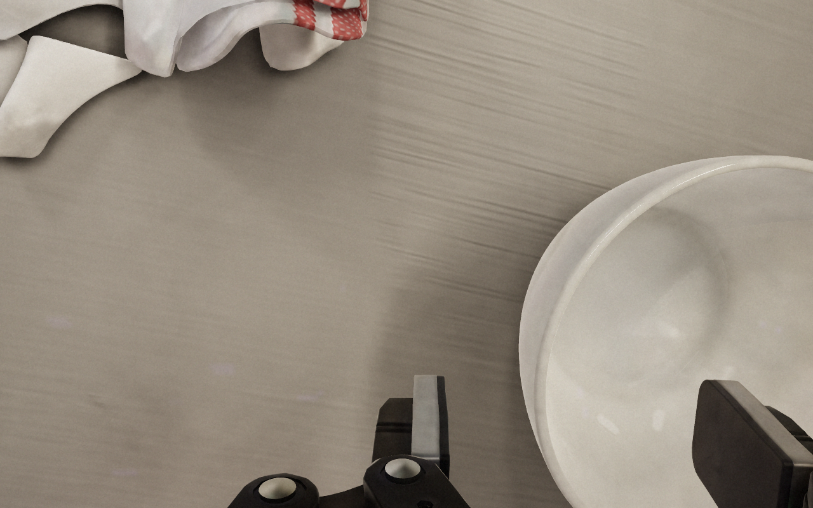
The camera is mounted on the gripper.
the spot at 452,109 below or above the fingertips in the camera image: above
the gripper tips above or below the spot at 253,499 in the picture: above
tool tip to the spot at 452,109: 0.137 m
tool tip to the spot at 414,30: 0.150 m
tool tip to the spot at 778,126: 0.190 m
